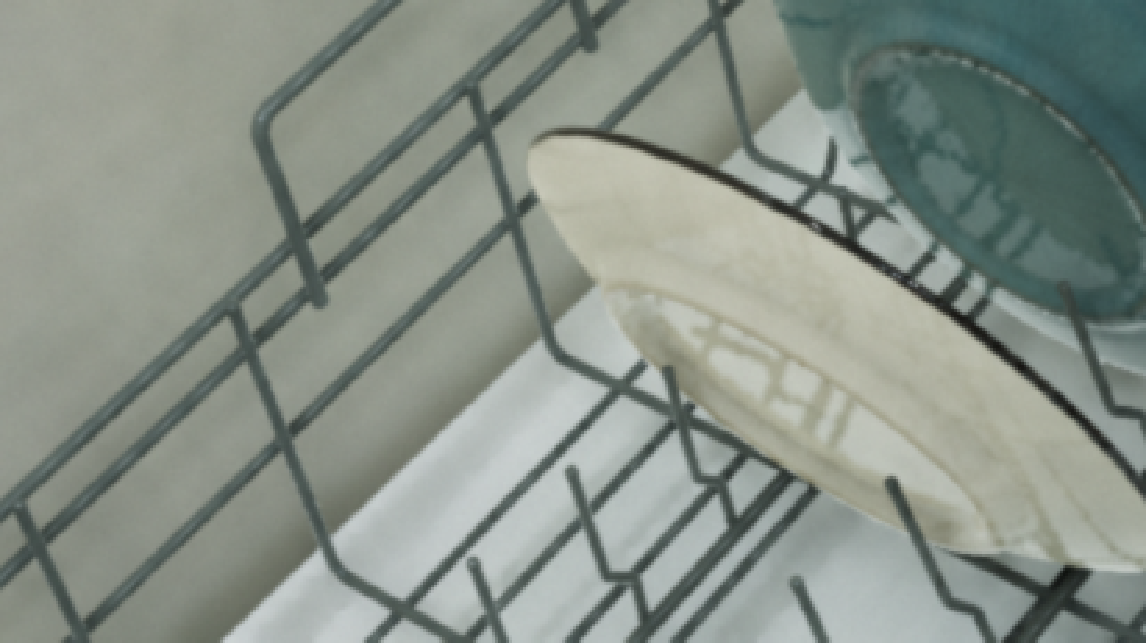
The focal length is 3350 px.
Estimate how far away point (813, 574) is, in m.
1.080
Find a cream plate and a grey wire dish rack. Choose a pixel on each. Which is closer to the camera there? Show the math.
Cream plate: pixel (1025, 463), depth ≈ 89.3 cm
Grey wire dish rack: pixel (237, 293), depth ≈ 99.2 cm
Compare the depths: 89.3 < 99.2
Closer to the camera: cream plate
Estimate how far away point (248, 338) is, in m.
0.996
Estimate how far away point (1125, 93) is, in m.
0.926
